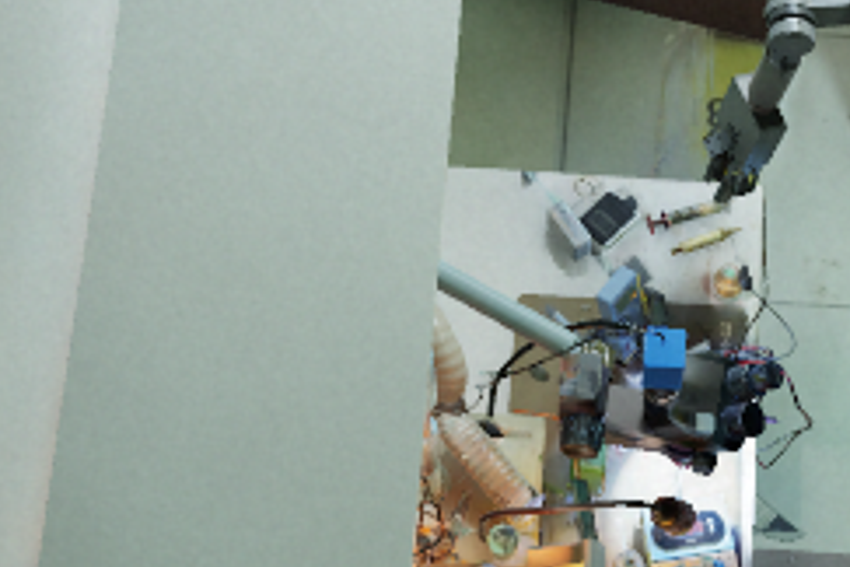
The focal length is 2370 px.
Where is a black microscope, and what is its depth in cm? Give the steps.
Position in the image: (669, 418)
Opposite edges: (560, 386), (762, 411)
Span in pixels = √((762 − 560)² + (411 − 386)²) = 204 px
Physical span ≈ 24.9 cm
Depth = focal length × physical span / span in pixels = 2370 × 24.9 / 204 = 289.3 cm
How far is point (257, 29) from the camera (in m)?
2.539
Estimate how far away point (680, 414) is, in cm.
289.5
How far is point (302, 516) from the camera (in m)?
2.348
